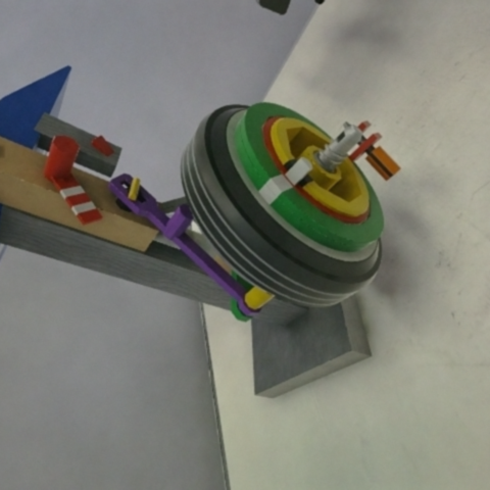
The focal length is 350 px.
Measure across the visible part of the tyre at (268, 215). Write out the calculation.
Physical size ≈ 13.8 cm
Opposite edges: (191, 138), (349, 296)
Size in pixels = √((349 - 191)² + (296 - 138)²) = 223 px
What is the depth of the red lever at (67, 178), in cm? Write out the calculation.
Physical size ≈ 5.7 cm
Opposite edges: (54, 137), (83, 225)
Size in pixels = √((83 - 54)² + (225 - 137)²) = 93 px
Distance from the camera = focal length · physical size / size in pixels = 350 · 5.7 / 93 = 21.5 cm
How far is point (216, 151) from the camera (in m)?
0.210
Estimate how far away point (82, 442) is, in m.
0.398
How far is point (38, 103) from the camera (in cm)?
31.0
